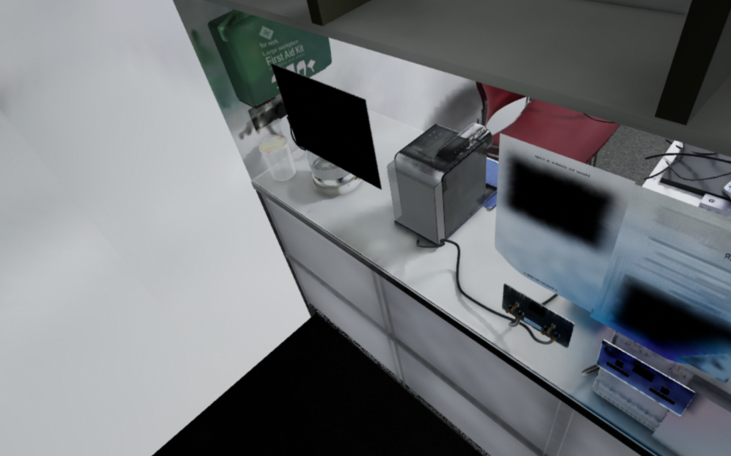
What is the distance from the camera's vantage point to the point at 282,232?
1.860 metres

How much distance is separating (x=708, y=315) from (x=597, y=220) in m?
0.184

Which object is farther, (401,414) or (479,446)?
(401,414)

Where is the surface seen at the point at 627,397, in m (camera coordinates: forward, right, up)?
(0.898, 0.505, -0.328)

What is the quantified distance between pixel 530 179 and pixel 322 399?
1617 millimetres

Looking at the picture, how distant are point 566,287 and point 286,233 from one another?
4.043ft

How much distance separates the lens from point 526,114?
239.2cm

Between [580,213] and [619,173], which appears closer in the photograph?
[580,213]

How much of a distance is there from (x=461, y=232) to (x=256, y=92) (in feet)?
2.480

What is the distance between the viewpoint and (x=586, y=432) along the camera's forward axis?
1053 mm

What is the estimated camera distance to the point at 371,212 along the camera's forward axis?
1.484 metres

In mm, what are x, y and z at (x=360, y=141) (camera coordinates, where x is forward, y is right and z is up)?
(988, -11, 184)

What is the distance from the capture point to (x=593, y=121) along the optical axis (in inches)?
86.39

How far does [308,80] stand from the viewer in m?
0.993

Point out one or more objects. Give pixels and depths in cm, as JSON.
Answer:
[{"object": "translucent container", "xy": [271, 145], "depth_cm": 160.6}, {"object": "socket", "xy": [660, 385], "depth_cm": 76.6}, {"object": "coffee machine power cord", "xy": [493, 311], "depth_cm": 113.3}]

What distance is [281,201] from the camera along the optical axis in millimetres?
1599

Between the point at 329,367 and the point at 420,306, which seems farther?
the point at 329,367

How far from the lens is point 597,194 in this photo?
2.058 ft
